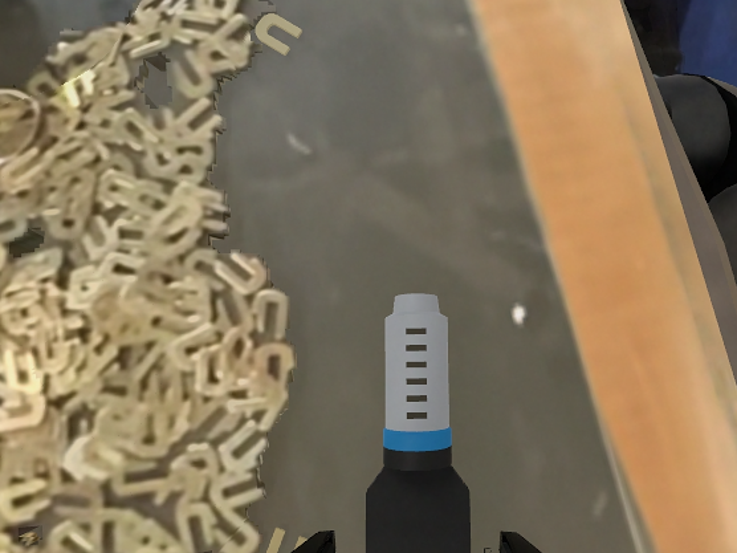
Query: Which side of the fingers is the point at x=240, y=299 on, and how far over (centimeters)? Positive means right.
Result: -4.2
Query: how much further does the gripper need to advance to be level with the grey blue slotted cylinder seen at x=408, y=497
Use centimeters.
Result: 0.7
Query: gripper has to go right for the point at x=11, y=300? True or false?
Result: false
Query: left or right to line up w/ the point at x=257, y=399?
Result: left
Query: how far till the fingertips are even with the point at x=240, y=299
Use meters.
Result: 0.028
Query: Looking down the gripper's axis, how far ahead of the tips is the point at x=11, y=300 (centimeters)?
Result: 2.4
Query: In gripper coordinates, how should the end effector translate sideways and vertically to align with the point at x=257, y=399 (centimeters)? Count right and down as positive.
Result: [-3.7, -2.3]
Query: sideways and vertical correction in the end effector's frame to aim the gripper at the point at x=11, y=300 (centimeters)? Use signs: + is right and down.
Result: [-9.2, -4.5]
